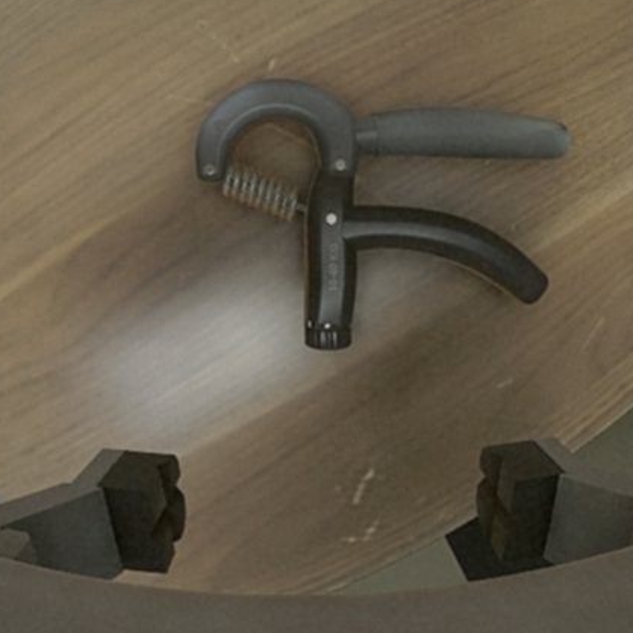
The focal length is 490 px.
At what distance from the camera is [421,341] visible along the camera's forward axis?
213 millimetres

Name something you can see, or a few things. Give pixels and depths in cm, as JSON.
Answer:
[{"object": "hand grip exerciser", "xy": [433, 137], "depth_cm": 17.6}]

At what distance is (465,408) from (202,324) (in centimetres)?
12.6

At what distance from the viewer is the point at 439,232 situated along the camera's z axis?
18.3cm

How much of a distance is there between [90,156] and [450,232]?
0.519 feet

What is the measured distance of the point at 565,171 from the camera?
0.664 feet

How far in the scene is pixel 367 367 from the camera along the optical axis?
0.702 ft

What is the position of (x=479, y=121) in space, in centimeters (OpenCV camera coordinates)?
(6.4, -7.7, 17.5)

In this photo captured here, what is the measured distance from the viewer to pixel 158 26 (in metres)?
0.183

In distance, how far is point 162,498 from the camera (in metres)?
0.078

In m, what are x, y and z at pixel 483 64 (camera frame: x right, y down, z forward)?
(0.076, -0.114, 0.192)

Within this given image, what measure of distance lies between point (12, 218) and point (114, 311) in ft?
0.222

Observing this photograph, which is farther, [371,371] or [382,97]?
[371,371]

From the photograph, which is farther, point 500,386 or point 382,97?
point 500,386

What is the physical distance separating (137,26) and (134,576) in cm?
27.6

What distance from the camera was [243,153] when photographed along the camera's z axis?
7.69 inches

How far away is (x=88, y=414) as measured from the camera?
21.2 cm
